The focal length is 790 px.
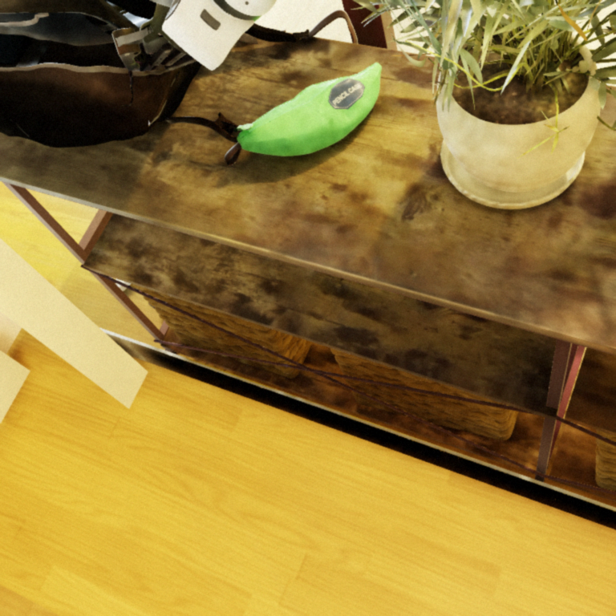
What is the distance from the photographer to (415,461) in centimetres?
162.3

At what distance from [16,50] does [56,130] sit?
1.064 feet

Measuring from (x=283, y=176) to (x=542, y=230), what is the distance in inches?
13.53

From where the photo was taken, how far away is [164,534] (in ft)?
5.486

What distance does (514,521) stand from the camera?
153.1cm

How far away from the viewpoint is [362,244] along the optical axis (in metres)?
0.980

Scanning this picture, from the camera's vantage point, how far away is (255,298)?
1335 millimetres

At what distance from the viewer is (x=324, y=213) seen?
1012 mm

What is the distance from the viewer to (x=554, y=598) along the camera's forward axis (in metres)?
1.458

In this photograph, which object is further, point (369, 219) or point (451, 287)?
point (369, 219)

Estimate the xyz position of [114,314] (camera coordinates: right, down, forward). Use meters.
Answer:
(-0.478, 0.017, 1.940)

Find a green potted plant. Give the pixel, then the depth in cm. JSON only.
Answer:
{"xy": [542, 89], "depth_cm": 84.5}

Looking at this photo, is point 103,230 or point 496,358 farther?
point 103,230

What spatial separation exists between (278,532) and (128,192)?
2.746 feet

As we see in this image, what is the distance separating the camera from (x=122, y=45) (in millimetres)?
836

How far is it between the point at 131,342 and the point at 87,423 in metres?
0.254

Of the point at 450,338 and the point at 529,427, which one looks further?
the point at 529,427

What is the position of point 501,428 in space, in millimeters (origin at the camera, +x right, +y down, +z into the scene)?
(358, 223, 1452)
